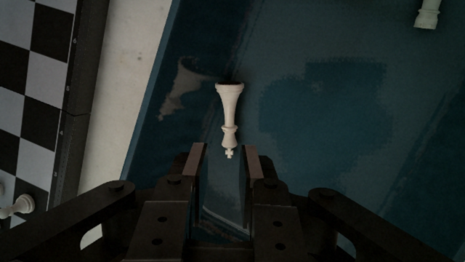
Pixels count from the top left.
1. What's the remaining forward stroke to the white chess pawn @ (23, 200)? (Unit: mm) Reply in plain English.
The approach-axis offset between the TCP and the white chess pawn @ (23, 200) is 98 millimeters.
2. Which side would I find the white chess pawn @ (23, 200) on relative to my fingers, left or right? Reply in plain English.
To bring the tool in line with the white chess pawn @ (23, 200), nudge it left.
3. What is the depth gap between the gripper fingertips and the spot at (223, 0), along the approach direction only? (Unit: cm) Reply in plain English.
In the gripper's forward direction, the gap from the tips to the spot at (223, 0) measures 6.4 centimeters.
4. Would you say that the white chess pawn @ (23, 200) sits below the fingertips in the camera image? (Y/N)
Y.
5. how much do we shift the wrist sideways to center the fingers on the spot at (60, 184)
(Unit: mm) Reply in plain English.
The TCP must translate sideways to align with the spot at (60, 184), by 131 millimeters left.
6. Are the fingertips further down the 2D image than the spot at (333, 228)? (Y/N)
N.
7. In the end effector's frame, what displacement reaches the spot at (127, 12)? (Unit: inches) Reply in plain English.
The TCP reaches the spot at (127, 12) after a tool-frame translation of 2.8 inches left, 2.7 inches up and 4.5 inches forward.
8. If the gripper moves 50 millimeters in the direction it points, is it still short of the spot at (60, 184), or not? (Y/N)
Y
